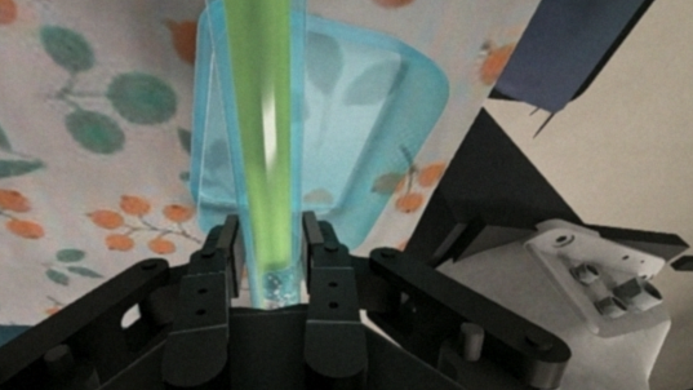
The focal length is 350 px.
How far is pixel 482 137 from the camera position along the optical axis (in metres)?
0.450

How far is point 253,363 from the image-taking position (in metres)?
0.071

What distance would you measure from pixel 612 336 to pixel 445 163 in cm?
16.6

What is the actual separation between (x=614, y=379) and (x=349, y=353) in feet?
0.903

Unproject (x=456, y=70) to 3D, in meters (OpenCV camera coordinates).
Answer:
(0.057, -0.067, 0.212)

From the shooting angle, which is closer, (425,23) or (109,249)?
(425,23)

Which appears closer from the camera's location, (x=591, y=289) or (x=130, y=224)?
(x=130, y=224)

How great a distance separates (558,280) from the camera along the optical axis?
11.23 inches

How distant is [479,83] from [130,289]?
208 mm

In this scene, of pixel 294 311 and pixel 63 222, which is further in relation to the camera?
pixel 63 222

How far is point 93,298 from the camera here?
0.281ft

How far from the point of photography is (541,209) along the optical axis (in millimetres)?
364

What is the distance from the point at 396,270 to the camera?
11.0 cm

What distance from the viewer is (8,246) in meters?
0.234

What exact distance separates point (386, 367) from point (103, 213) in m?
0.245

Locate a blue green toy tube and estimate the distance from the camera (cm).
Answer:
(269, 185), 11.7 cm

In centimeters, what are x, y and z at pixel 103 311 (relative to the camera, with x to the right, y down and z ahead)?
(-6.4, 3.1, 8.1)

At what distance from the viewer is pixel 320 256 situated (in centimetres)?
11.6
